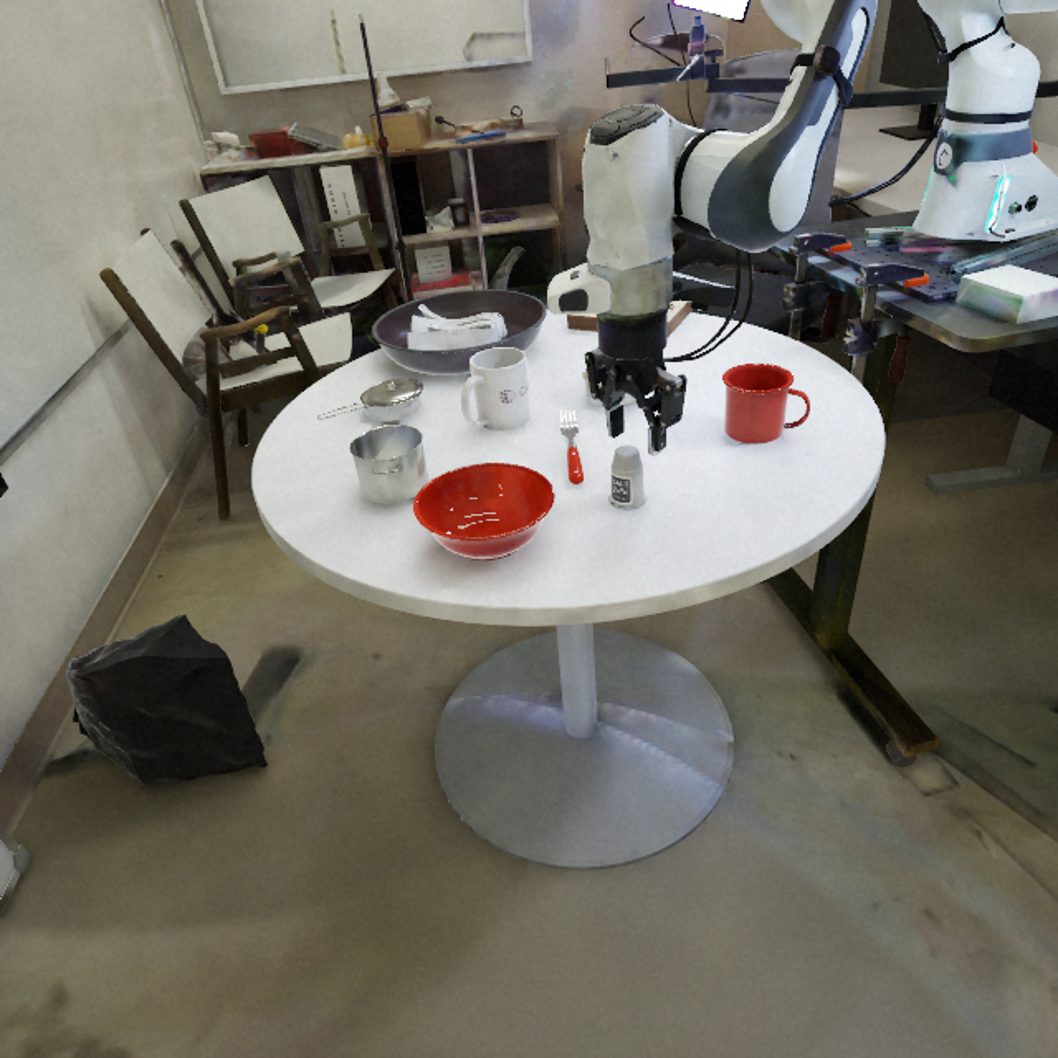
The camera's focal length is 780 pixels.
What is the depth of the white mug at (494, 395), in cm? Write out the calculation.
Real size ≈ 12.5 cm
Edge pixels: (491, 349), (498, 431)
Size in the image = √((498 - 491)² + (431 - 349)²) = 82 px
Distance from the camera = focal length × real size / size in the image = 780 × 12.5 / 82 = 118.9 cm
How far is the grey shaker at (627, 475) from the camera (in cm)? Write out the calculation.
Real size ≈ 8.0 cm
Edge pixels: (627, 445), (627, 510)
Size in the image = 510 - 445 = 65 px
Distance from the camera = focal length × real size / size in the image = 780 × 8.0 / 65 = 96.0 cm
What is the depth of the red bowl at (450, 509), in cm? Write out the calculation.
Real size ≈ 15.3 cm
Edge pixels: (413, 511), (548, 511)
Size in the image = 548 - 413 = 135 px
Distance from the camera = focal length × real size / size in the image = 780 × 15.3 / 135 = 88.4 cm
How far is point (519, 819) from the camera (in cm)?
142.3
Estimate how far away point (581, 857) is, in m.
1.354
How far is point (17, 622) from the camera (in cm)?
162.9
